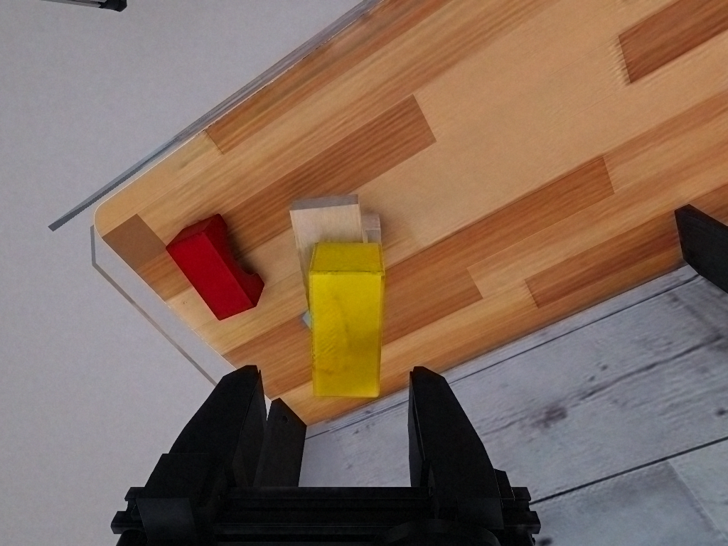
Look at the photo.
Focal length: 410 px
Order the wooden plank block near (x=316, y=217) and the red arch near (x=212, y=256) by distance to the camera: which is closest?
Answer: the wooden plank block
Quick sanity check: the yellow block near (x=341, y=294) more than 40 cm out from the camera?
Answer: nope
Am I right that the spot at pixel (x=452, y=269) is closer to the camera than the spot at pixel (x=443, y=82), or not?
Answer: nope
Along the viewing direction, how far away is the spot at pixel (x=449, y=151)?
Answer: 25.5 cm
